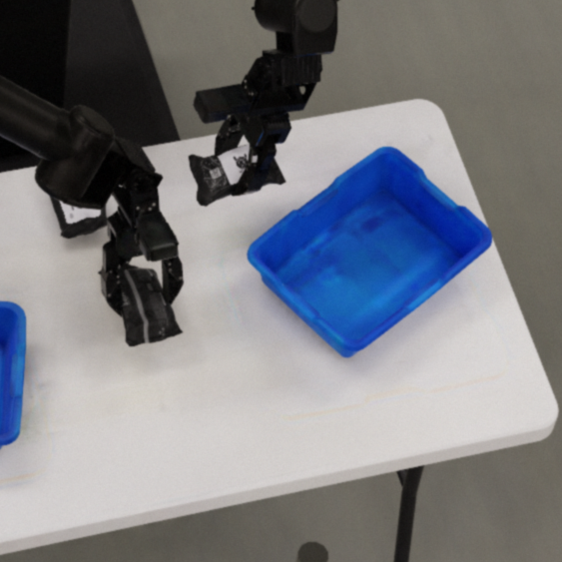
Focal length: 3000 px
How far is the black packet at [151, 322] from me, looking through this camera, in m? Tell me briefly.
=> I'd estimate 4.4 m.
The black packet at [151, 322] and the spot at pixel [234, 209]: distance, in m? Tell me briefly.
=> About 0.3 m apart.
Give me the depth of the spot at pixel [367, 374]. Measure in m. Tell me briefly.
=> The spot at pixel [367, 374] sits about 4.5 m away.
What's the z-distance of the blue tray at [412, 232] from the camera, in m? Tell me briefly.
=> I'd estimate 4.6 m.
